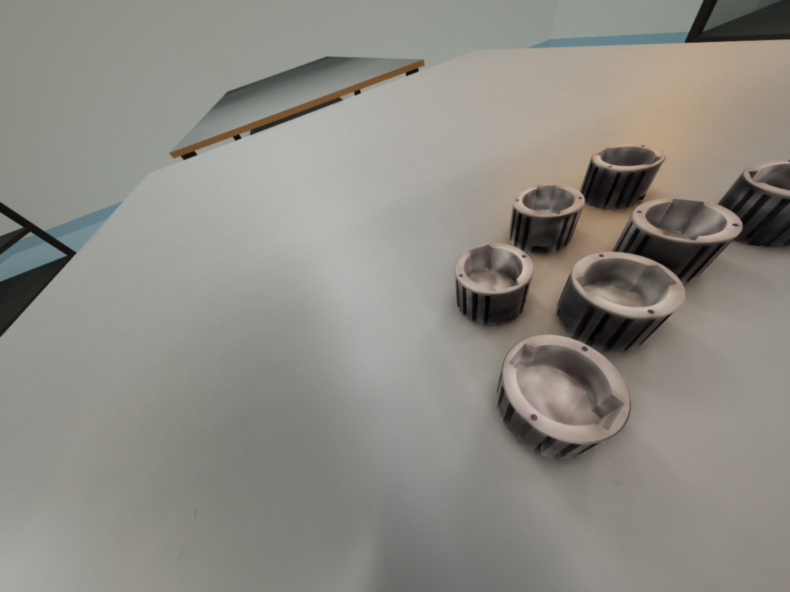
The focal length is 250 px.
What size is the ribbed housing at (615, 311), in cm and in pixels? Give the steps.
Real size ≈ 6.1 cm
Endpoints: (600, 350), (639, 255)
Size in the image = √((639 - 600)² + (350 - 255)²) = 103 px
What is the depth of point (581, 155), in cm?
30.6
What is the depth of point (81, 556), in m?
0.147
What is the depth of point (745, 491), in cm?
10.7
